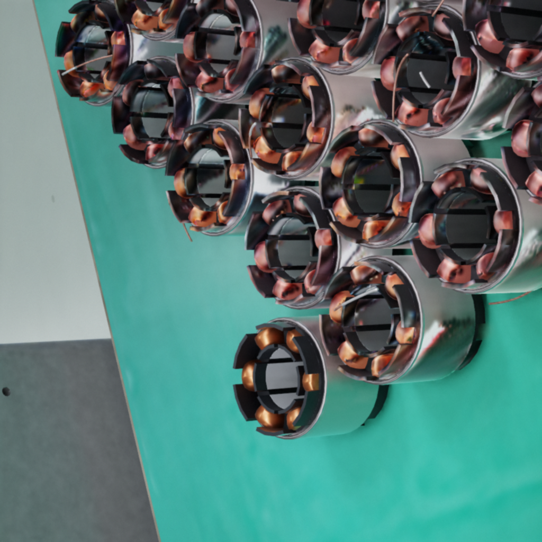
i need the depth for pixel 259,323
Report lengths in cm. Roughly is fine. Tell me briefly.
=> Close to 70 centimeters.
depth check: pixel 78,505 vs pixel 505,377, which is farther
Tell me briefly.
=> Pixel 78,505 is farther.
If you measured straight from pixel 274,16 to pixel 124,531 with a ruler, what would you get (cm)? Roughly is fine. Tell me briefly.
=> Just about 26 centimeters.
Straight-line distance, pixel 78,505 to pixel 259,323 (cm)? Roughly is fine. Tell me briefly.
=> Roughly 14 centimeters.
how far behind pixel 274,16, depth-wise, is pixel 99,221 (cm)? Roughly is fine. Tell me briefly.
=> Roughly 13 centimeters farther from the camera.
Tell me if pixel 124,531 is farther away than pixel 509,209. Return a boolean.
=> True
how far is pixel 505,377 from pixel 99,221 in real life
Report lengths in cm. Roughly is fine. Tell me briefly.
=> It's about 24 centimeters.
